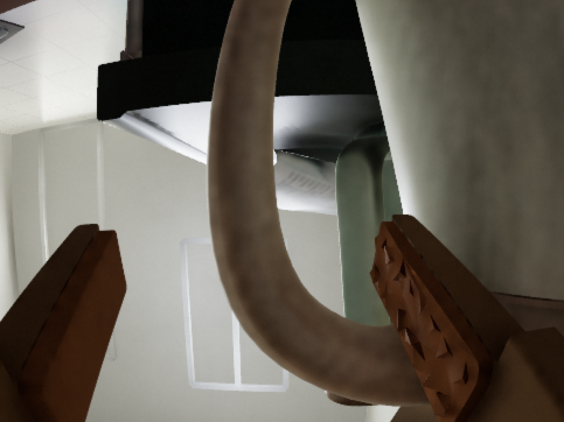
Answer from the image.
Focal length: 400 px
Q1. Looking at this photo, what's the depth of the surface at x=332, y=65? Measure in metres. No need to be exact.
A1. roughly 0.24 metres

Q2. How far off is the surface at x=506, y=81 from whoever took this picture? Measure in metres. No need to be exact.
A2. roughly 0.08 metres

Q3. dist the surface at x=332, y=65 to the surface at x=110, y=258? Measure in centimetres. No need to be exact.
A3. roughly 21 centimetres

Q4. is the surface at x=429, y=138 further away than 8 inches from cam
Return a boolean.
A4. false

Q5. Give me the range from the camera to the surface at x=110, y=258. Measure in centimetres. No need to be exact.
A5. roughly 6 centimetres

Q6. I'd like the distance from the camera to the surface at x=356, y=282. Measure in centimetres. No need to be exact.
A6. roughly 25 centimetres

